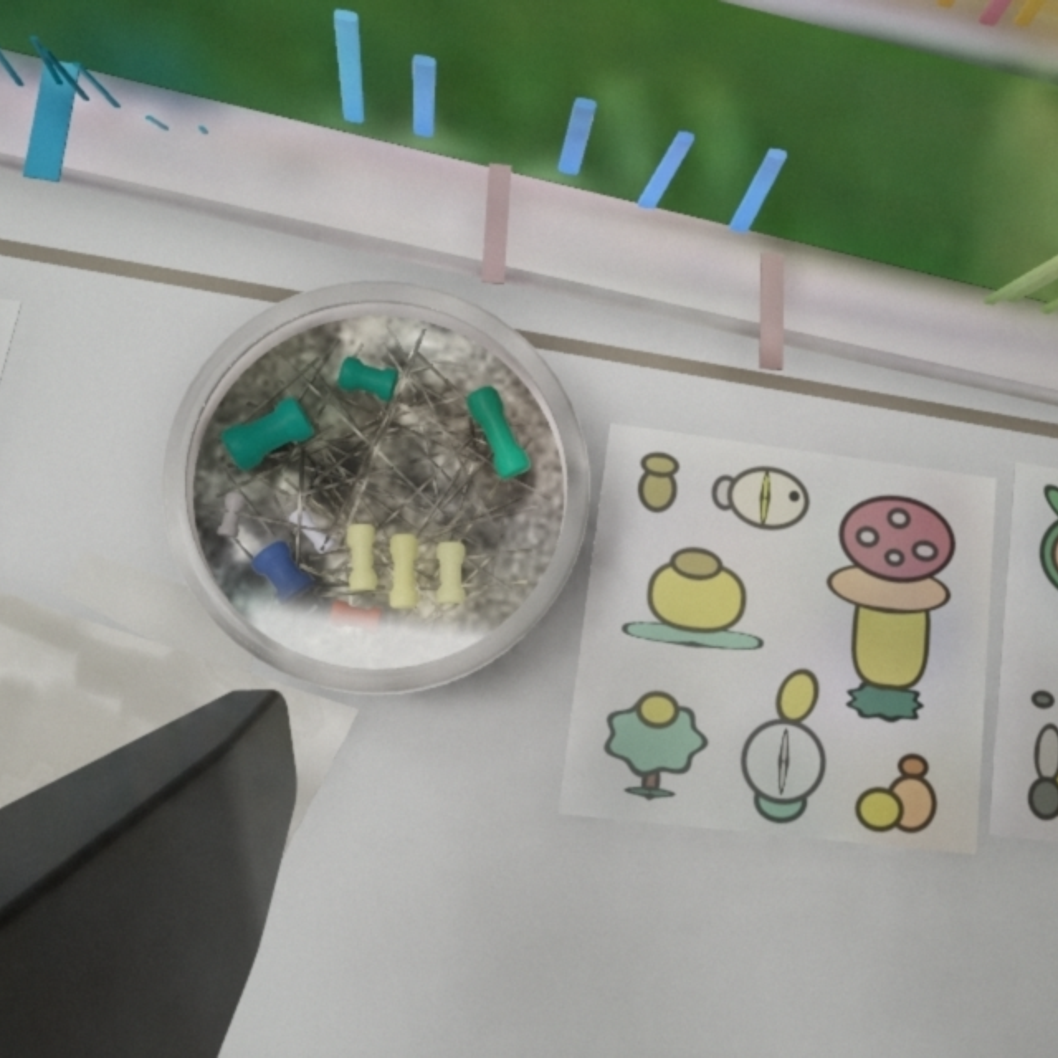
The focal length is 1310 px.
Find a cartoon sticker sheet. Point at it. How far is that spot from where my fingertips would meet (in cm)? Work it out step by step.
Where the fingertips would meet: at (804, 740), depth ~ 11.1 cm
Cartoon sticker sheet: at (721, 612), depth ~ 22.8 cm
Ahead = object depth - fingertip depth = 22.8 - 11.1 = 11.7 cm
Right of the fingertips ~ -0.1 cm
Down from the fingertips ~ -0.3 cm
Total distance = sqrt(ahead**2 + right**2 + down**2) = sqrt(11.7**2 + (-0.1)**2 + (-0.3)**2) = 11.7 cm
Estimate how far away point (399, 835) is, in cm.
21.6
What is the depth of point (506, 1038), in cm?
21.4
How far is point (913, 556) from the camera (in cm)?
23.6
